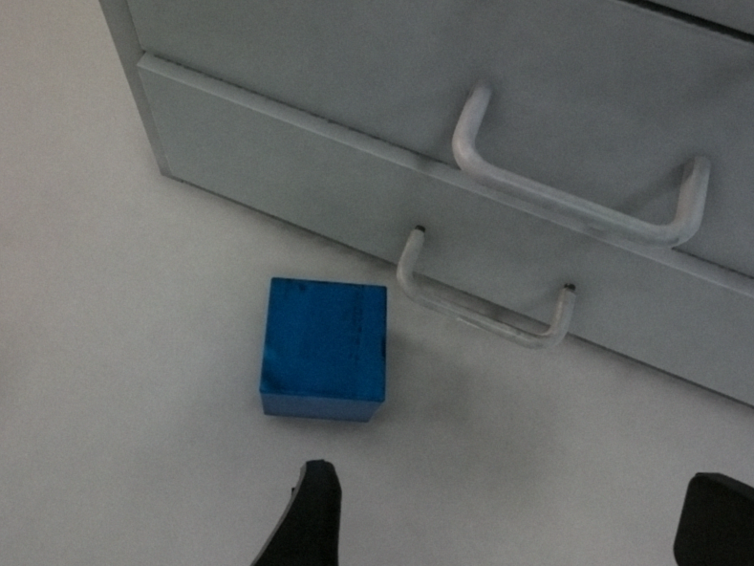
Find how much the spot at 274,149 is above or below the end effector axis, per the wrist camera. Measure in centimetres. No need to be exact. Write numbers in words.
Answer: seven centimetres up
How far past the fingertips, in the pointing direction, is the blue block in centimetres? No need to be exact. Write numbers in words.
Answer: eleven centimetres
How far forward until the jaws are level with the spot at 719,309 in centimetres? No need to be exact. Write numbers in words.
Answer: nine centimetres
